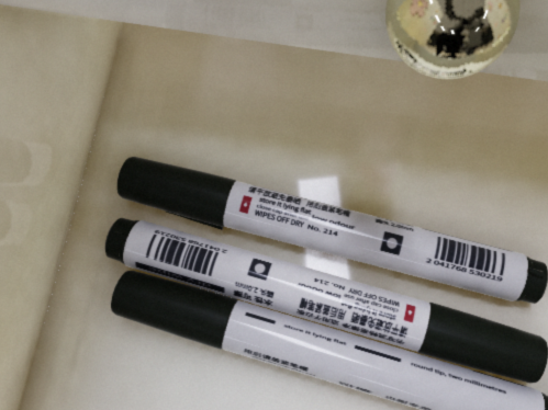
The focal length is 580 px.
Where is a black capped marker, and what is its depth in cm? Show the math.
Pixel: (365, 302)
Edges: (107, 234), (427, 328)
Span in the image = √((427 - 107)² + (328 - 234)²) = 334 px
True span ≈ 10.1 cm
Depth = focal length · true span / span in the image = 580 · 10.1 / 334 = 17.5 cm
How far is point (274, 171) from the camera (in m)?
0.20
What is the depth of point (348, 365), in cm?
16.9
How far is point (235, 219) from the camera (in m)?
0.18
